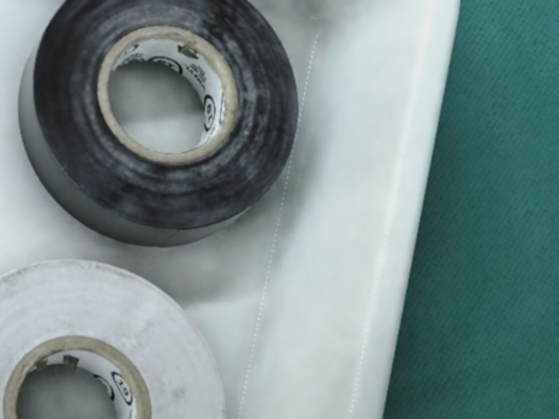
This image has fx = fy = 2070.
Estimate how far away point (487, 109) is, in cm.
58.1
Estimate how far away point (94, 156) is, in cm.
52.1
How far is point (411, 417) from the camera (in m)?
0.554
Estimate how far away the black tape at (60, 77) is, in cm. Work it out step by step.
Real size: about 7.2 cm
Edge pixels: (19, 123), (297, 123)
Size in pixels = 297 - 19 = 278 px
Distance from the camera = focal length * real size / size in pixels = 2070 * 7.2 / 278 = 53.6 cm
